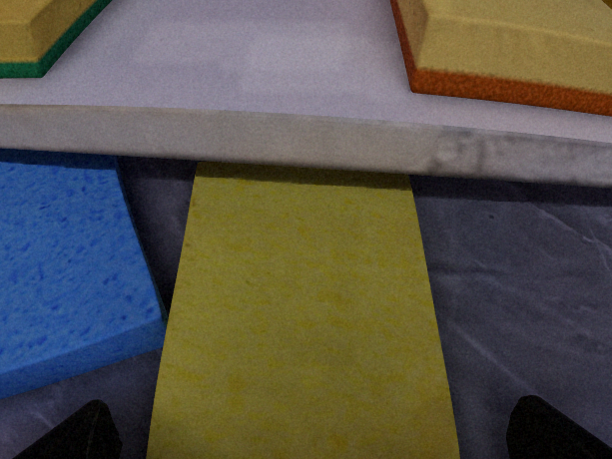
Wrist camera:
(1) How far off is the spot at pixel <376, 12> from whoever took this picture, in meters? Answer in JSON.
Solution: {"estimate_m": 0.138}
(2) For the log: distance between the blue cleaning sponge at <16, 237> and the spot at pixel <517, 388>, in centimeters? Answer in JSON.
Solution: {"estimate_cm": 16.7}
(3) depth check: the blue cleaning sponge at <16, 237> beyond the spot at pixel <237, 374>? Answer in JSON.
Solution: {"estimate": true}
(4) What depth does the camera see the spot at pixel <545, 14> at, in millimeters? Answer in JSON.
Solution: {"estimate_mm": 97}
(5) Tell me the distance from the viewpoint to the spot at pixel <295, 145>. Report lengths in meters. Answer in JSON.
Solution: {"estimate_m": 0.107}
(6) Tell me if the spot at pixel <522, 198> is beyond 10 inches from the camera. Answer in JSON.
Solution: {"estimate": false}
